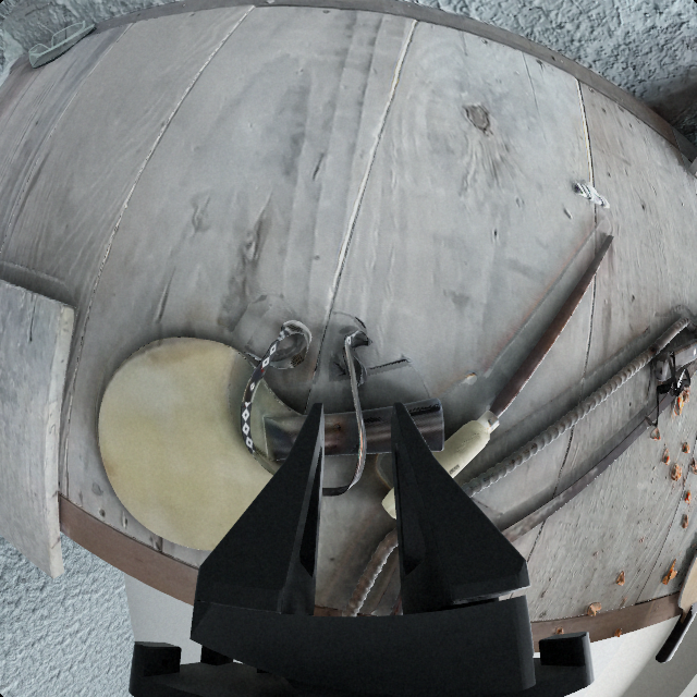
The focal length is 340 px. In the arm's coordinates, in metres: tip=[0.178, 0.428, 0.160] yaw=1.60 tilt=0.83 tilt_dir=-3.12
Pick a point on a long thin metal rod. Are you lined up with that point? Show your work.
Long thin metal rod: at (640, 363)
Spot straight below the gripper: (355, 398)
Gap right in the image ≈ 0.243 m
Gap up in the image ≈ 0.017 m
Image right, in the arm's axes = (cos(yaw), sin(yaw)) = (cos(1.60), sin(1.60)) = (-0.029, 1.000)
Image up, in the arm's axes = (-sin(yaw), cos(yaw)) = (-1.000, -0.029)
Move = gap right · image right + gap up · image up = 0.243 · (-0.029, 1.000) + 0.017 · (-1.000, -0.029) = (-0.024, 0.243) m
New position = tip + move = (0.178, 0.428) + (-0.024, 0.243) = (0.154, 0.671) m
Length of the move = √((-0.024)² + 0.243²) = 0.244 m
Lined up (within 0.02 m)? 0.244 ≥ 0.02, so no
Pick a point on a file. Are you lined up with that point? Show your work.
File: at (469, 436)
Spot straight below the gripper: (355, 398)
Gap right in the image ≈ 0.073 m
Gap up in the image ≈ -0.026 m
Image right, in the arm's axes = (cos(yaw), sin(yaw)) = (cos(1.60), sin(1.60)) = (-0.029, 1.000)
Image up, in the arm's axes = (-sin(yaw), cos(yaw)) = (-1.000, -0.029)
Move = gap right · image right + gap up · image up = 0.073 · (-0.029, 1.000) + (-0.026) · (-1.000, -0.029) = (0.024, 0.074) m
New position = tip + move = (0.178, 0.428) + (0.024, 0.074) = (0.202, 0.502) m
Length of the move = √(0.024² + 0.074²) = 0.078 m
Lined up (within 0.02 m)? 0.078 ≥ 0.02, so no
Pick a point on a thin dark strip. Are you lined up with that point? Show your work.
Thin dark strip: at (676, 386)
Spot straight below the gripper: (355, 398)
Gap right in the image ≈ 0.278 m
Gap up in the image ≈ -0.004 m
Image right, in the arm's axes = (cos(yaw), sin(yaw)) = (cos(1.60), sin(1.60)) = (-0.029, 1.000)
Image up, in the arm's axes = (-sin(yaw), cos(yaw)) = (-1.000, -0.029)
Move = gap right · image right + gap up · image up = 0.278 · (-0.029, 1.000) + (-0.004) · (-1.000, -0.029) = (-0.004, 0.278) m
New position = tip + move = (0.178, 0.428) + (-0.004, 0.278) = (0.174, 0.706) m
Length of the move = √((-0.004)² + 0.278²) = 0.278 m
Lined up (within 0.02 m)? 0.278 ≥ 0.02, so no
